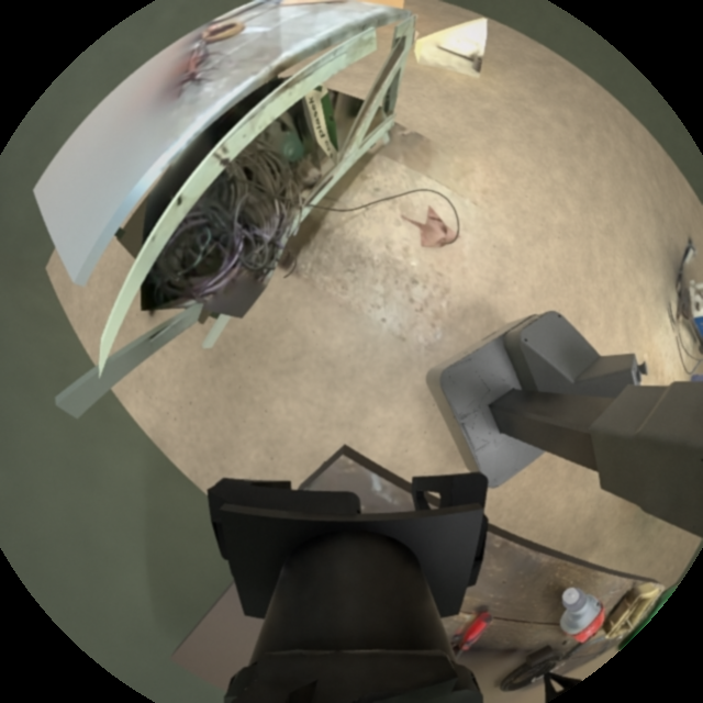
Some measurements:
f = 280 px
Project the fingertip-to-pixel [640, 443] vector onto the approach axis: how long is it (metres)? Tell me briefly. That'd be 0.051 meters.
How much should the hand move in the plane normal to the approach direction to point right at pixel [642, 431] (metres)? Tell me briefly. You'd move 0.430 meters to the right and 0.014 meters down.
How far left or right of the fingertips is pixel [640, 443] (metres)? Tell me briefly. 0.432 meters to the right, more or less.
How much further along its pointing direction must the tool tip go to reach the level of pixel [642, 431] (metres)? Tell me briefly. Roughly 0.050 meters ahead of the tips.
